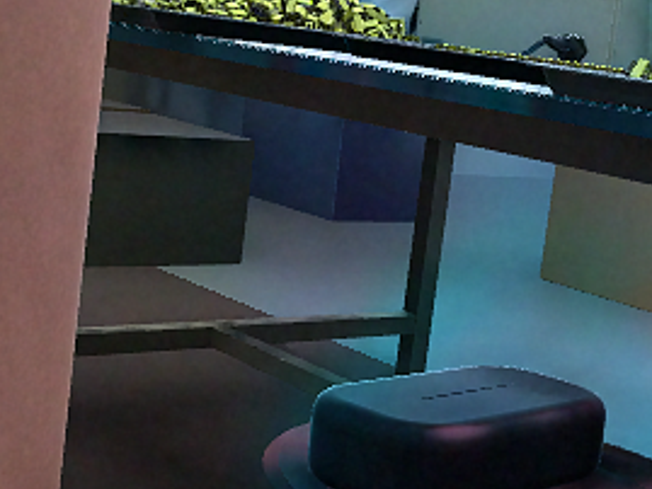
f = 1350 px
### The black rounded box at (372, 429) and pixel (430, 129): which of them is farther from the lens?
Pixel (430, 129)

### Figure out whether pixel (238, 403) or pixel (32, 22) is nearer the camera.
Pixel (32, 22)

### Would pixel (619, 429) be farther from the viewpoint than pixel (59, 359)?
Yes

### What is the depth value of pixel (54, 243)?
Roughly 39.7 in

